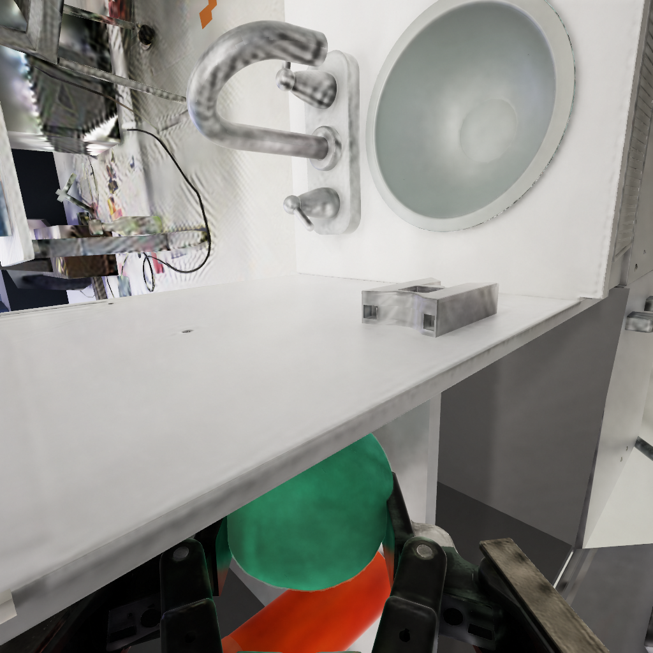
Lining up the fingers on the faucet spout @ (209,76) means moving them 6 cm to the left and 19 cm up.
The separation between the fingertips and the faucet handle @ (300,84) measures 32 cm.
Depth aside, aligning with the sink bowl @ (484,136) needs a move of 14 cm to the right and 18 cm up.
The faucet spout appears at a camera distance of 24 cm.
